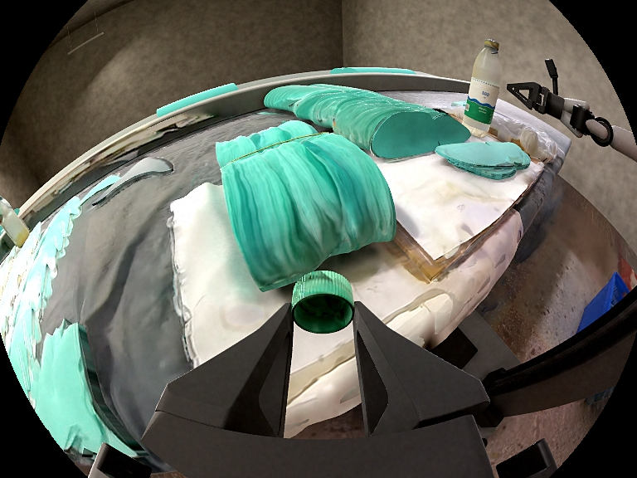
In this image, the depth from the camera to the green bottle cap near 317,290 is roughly 4.0 inches.
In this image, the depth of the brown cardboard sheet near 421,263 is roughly 7.0 inches.
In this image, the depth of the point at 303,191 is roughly 6.2 inches.
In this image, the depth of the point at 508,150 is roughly 12.0 inches.
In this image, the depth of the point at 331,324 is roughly 4.6 inches.
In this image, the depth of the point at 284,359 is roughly 3.6 inches.
